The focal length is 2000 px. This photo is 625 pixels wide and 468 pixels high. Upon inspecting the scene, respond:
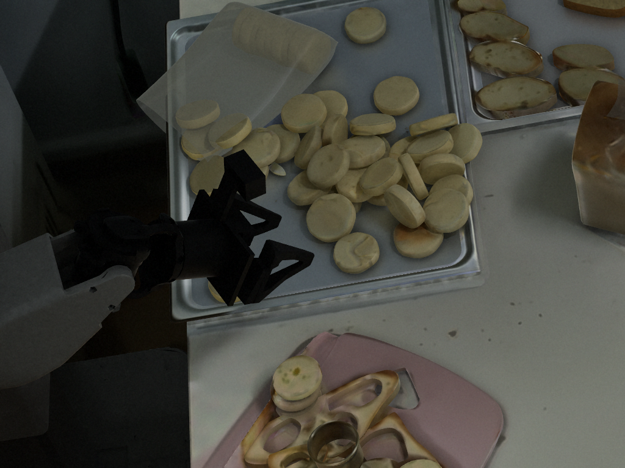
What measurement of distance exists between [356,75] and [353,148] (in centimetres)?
14.8

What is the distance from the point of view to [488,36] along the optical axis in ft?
7.67

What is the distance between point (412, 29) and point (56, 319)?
722 millimetres

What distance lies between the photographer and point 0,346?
6.096 ft

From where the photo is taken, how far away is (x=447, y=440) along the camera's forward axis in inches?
79.61

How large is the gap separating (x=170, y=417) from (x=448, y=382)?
773 mm

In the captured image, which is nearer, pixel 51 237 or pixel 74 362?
pixel 51 237

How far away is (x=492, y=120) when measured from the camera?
89.14 inches

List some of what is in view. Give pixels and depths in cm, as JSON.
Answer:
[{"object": "translucent plastic bag", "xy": [221, 83], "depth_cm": 233.8}, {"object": "baguette slice", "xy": [520, 61], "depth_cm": 230.4}, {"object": "bread round", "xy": [439, 218], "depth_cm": 216.9}]

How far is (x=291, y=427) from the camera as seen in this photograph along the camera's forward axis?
2.07 m

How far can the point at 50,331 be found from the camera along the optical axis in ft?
6.11

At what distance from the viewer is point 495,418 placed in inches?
79.79

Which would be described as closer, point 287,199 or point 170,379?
point 287,199

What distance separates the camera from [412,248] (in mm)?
2171

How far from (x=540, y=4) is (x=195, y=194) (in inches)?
18.53

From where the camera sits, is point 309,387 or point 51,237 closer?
point 51,237

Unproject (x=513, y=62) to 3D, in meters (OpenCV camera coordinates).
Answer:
(0.232, -0.198, 2.305)

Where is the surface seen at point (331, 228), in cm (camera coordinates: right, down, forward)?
(2.1, -0.6, 220.6)
